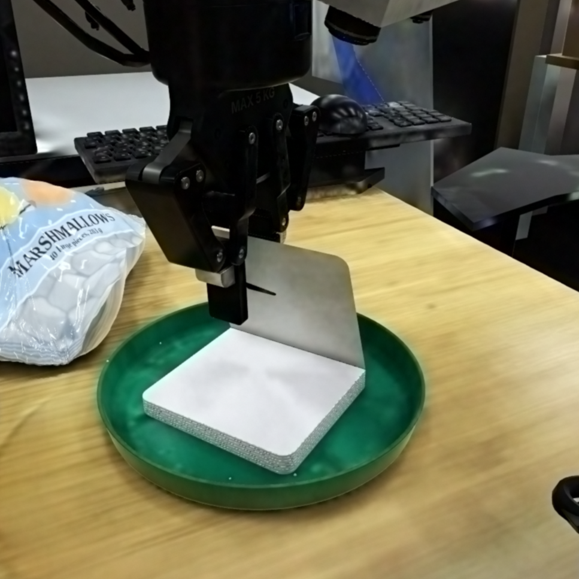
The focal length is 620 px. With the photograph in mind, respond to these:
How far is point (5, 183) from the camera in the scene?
1.439 ft

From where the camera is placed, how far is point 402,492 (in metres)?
0.305

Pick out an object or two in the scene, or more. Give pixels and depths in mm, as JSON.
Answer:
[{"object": "white abc book", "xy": [276, 400], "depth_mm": 344}, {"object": "mouse", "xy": [337, 117], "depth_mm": 669}]

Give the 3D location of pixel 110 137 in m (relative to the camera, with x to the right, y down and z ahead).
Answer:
(-0.190, -0.161, 0.658)

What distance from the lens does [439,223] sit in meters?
0.635

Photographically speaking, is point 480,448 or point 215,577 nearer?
point 215,577

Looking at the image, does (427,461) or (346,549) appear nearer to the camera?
(346,549)

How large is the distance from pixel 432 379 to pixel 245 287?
5.53 inches

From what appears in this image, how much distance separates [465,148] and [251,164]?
1.707m

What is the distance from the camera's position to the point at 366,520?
0.289 m

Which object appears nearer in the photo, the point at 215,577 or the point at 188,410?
the point at 215,577

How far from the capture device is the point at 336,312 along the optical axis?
13.59 inches

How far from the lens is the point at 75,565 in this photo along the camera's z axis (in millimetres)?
265

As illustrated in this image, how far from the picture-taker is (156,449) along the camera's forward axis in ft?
1.067

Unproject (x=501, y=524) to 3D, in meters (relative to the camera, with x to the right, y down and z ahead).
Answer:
(0.098, 0.108, 0.288)

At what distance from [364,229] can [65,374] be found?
33.2cm

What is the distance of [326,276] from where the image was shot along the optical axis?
0.328 metres

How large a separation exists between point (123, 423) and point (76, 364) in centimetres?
7.6
